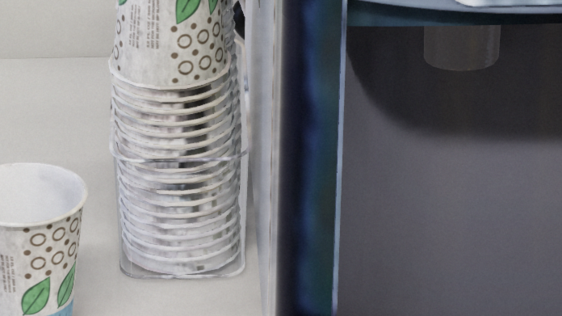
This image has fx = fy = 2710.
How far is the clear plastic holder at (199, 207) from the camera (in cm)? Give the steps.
Actual size ≈ 9.8 cm
Edges: (113, 166), (248, 157)
Apparent size = √((248 − 113)² + (166 − 157)²) = 135 px
Depth = focal length × actual size / apparent size = 2710 × 9.8 / 135 = 196.7 cm
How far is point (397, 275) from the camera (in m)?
1.840
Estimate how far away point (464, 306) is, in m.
1.867
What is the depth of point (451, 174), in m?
1.819
